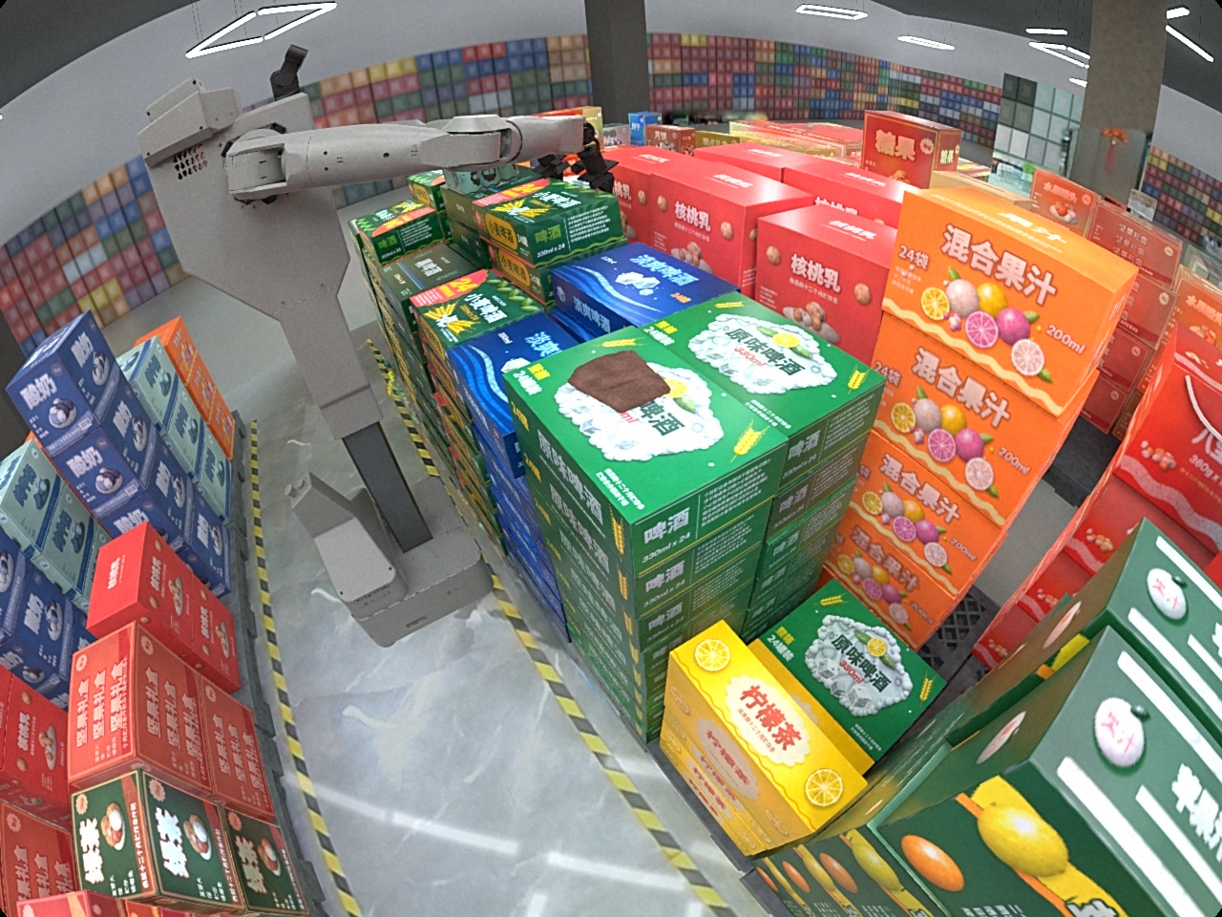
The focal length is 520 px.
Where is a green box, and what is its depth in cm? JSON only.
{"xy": [628, 475], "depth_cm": 68.5}
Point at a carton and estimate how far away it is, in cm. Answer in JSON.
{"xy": [88, 384], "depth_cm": 106.2}
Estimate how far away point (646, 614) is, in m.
0.803
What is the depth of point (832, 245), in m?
0.918
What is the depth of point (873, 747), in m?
0.898
